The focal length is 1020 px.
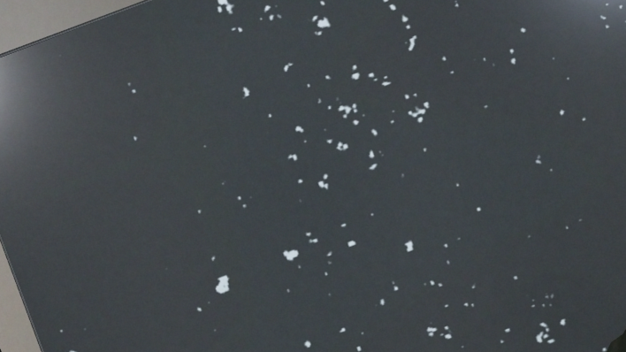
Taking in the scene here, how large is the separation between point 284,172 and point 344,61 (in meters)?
0.047

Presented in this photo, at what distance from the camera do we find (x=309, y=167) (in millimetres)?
385

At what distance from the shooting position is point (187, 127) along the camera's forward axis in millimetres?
384

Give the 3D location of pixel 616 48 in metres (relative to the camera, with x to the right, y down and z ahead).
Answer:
(0.114, -0.048, 0.387)

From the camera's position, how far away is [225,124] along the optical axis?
384mm

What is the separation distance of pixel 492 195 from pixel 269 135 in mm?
87

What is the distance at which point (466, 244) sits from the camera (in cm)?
38.6

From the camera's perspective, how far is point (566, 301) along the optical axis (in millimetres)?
387

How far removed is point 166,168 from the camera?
1.261 feet

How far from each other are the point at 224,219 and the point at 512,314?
0.114 metres

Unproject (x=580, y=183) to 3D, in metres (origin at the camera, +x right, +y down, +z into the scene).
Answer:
(0.101, 0.003, 0.387)

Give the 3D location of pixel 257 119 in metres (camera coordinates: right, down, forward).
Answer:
(-0.021, -0.021, 0.385)

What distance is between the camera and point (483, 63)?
386 mm

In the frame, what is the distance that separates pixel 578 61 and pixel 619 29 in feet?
0.064

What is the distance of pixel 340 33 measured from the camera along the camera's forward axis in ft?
1.263

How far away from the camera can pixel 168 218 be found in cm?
38.4

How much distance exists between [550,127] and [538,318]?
2.84 inches

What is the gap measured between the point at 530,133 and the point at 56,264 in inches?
7.28
